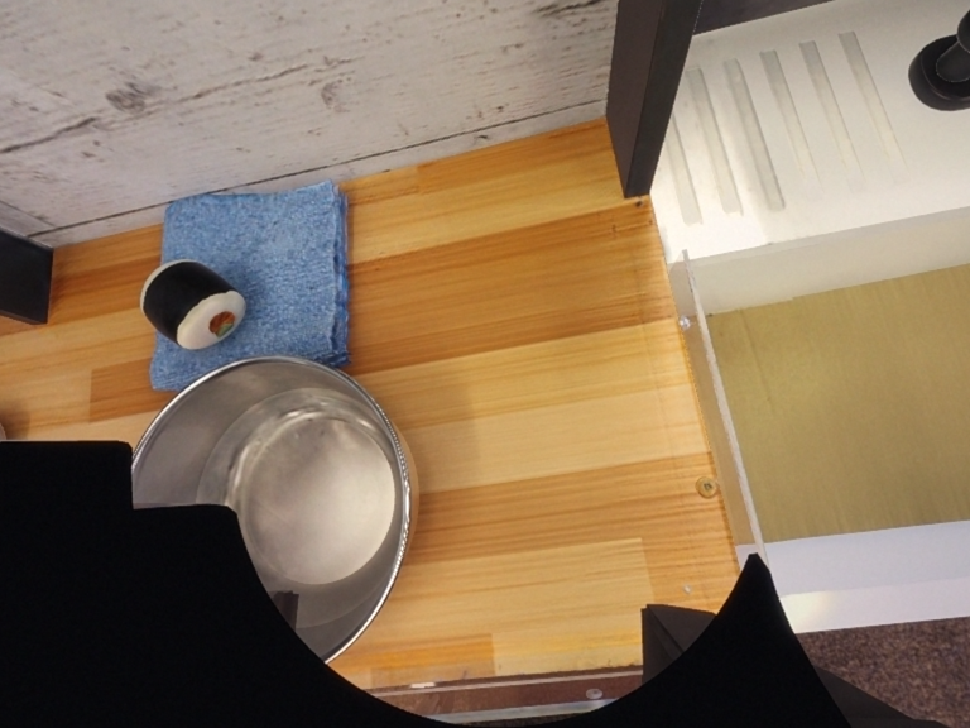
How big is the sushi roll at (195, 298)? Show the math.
Physical span ≈ 3.5 cm
Edges: (161, 333), (219, 275)
Span in the image = √((219 − 161)² + (333 − 275)²) = 82 px
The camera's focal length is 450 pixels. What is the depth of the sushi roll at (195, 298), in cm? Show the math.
Distance = focal length × physical span / span in the image = 450 × 3.5 / 82 = 19.2 cm
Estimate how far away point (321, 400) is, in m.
0.212
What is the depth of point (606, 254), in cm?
21.2
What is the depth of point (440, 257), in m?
0.224
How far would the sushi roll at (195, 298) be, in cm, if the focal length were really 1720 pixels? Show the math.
Distance = focal length × physical span / span in the image = 1720 × 3.5 / 82 = 73.4 cm
